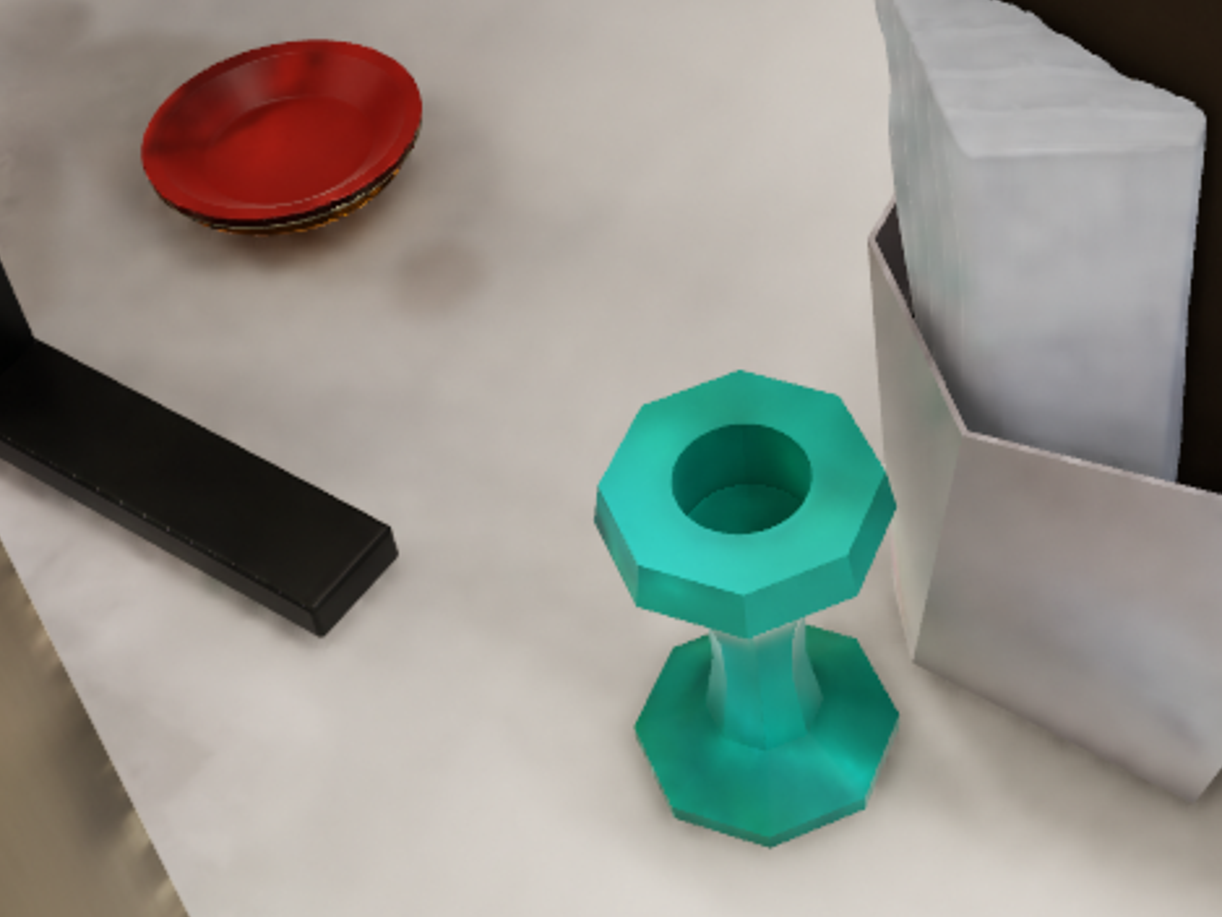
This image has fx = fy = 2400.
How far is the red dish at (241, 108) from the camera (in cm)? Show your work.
Actual span ≈ 17.5 cm
Edge pixels: (143, 164), (419, 95)
Span in the image = √((419 - 143)² + (164 - 95)²) = 284 px
Distance from the camera = focal length · actual span / span in the image = 2400 · 17.5 / 284 = 147.9 cm
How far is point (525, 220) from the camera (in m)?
1.50
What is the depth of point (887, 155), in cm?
151.8
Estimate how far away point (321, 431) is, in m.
1.40
